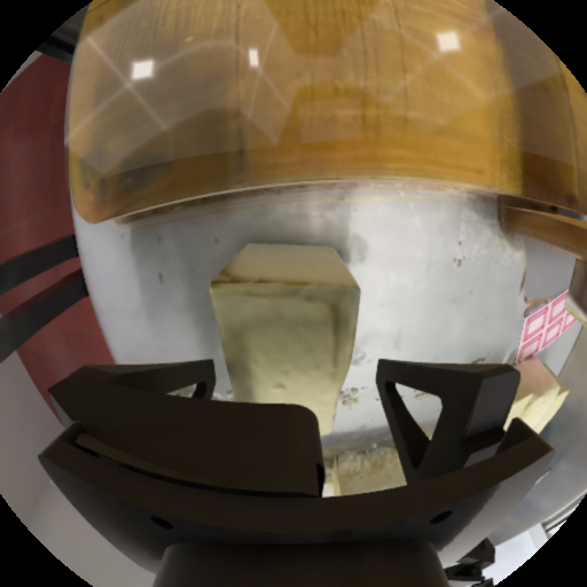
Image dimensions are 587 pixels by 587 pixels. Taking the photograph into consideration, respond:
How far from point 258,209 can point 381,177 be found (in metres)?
0.072

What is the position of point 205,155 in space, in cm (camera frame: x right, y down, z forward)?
(-4.2, -6.6, 9.9)

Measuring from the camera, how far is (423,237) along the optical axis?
14.7 centimetres

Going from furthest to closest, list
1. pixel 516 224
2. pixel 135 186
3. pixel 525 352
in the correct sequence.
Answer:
pixel 525 352, pixel 516 224, pixel 135 186

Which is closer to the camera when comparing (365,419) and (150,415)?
(150,415)

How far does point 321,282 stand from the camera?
0.323 feet

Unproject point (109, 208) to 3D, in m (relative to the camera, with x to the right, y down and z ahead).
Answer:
(-0.104, -0.048, 0.105)

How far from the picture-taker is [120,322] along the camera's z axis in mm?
167

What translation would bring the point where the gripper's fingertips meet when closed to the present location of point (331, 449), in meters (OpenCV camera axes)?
(0.042, 0.136, 0.112)

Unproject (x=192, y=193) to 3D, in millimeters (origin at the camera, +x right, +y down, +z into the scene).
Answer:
(-50, -49, 106)

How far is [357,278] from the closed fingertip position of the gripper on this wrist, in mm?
74

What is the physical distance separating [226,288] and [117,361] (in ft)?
0.576

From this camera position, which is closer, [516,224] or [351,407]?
[516,224]

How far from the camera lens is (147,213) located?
136 millimetres

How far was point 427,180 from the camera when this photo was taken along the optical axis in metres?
0.106

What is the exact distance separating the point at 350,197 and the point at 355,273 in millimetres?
49

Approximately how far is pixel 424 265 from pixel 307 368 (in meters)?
0.110

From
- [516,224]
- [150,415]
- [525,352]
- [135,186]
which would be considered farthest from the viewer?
[525,352]

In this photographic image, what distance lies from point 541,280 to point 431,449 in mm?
243

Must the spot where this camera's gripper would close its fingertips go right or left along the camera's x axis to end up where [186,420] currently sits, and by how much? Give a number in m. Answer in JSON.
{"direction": "left", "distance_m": 0.023}

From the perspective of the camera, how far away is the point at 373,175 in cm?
10.6

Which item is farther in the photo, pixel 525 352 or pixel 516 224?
pixel 525 352

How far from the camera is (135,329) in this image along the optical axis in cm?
17.0

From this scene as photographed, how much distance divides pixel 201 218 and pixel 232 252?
0.030m

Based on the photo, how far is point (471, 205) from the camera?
0.449 ft

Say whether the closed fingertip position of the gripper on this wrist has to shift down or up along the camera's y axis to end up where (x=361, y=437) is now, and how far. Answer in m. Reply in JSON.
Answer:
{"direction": "down", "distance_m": 0.116}

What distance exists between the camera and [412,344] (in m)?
0.181
